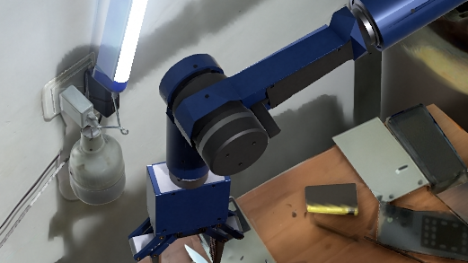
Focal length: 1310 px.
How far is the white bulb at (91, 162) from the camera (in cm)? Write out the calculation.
True size ≈ 7.0 cm
Edge pixels: (69, 162), (123, 162)
Apparent size = 123 − 69 = 54 px
Depth = focal length × true size / apparent size = 1310 × 7.0 / 54 = 169.8 cm
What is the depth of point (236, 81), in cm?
121.4
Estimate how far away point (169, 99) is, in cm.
123.3
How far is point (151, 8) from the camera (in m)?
1.660
